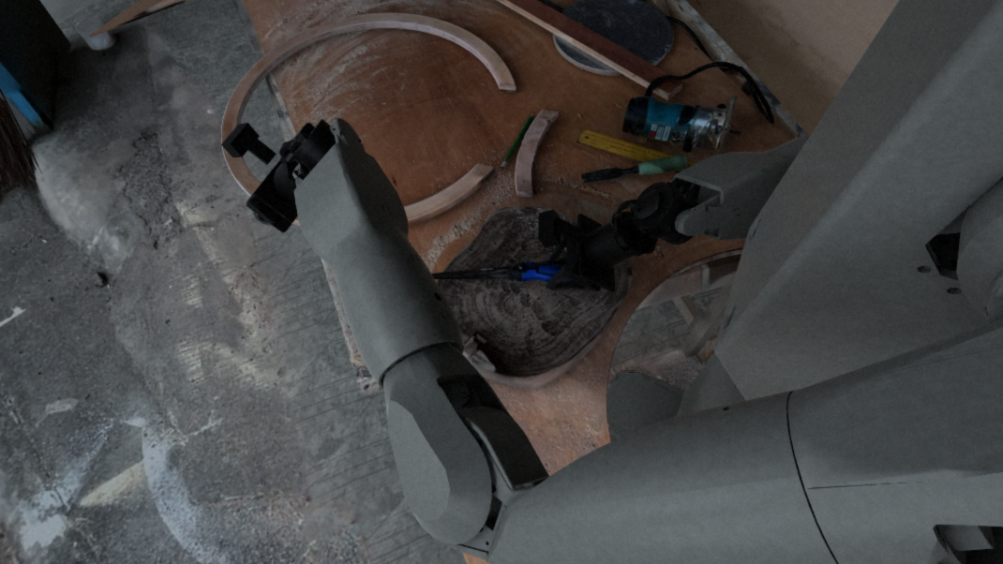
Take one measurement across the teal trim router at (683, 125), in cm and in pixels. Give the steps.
True size: about 18.5 cm
Edge pixels: (622, 125), (729, 125)
Size in pixels = 729 - 622 = 107 px
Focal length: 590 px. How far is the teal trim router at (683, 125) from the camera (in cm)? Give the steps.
Distance from the camera = focal length * true size / size in pixels = 590 * 18.5 / 107 = 102.0 cm
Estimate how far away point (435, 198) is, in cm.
107.5
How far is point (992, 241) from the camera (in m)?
0.326
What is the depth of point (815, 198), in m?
0.451
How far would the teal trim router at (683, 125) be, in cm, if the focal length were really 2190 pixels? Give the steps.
Distance from the camera = focal length * true size / size in pixels = 2190 * 18.5 / 107 = 378.6 cm
